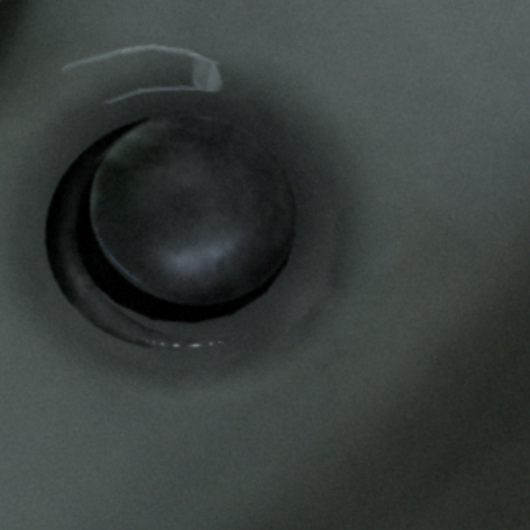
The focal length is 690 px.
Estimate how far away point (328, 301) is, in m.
0.123
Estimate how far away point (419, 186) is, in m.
0.128
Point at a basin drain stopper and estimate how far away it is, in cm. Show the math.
Pixel: (176, 219)
Edges: (90, 210), (296, 210)
Size in pixels = 296 - 90 = 206 px
Real size ≈ 3.5 cm
Distance from the camera = focal length · real size / size in pixels = 690 · 3.5 / 206 = 11.7 cm
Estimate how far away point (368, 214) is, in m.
0.129
